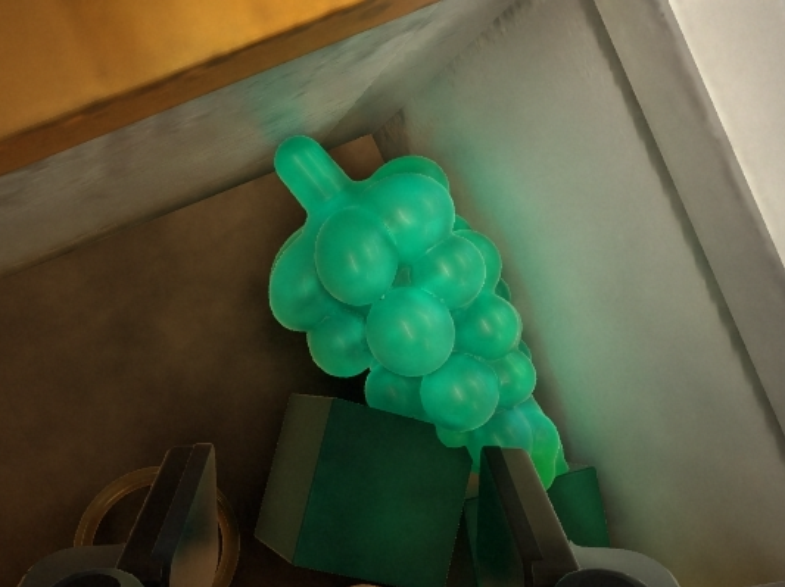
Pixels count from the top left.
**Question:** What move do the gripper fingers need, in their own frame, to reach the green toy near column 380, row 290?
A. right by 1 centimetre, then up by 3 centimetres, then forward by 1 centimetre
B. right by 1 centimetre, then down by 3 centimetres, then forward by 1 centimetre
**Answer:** A

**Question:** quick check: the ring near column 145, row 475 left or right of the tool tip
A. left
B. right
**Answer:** A

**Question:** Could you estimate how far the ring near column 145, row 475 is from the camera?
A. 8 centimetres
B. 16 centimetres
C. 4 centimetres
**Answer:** B

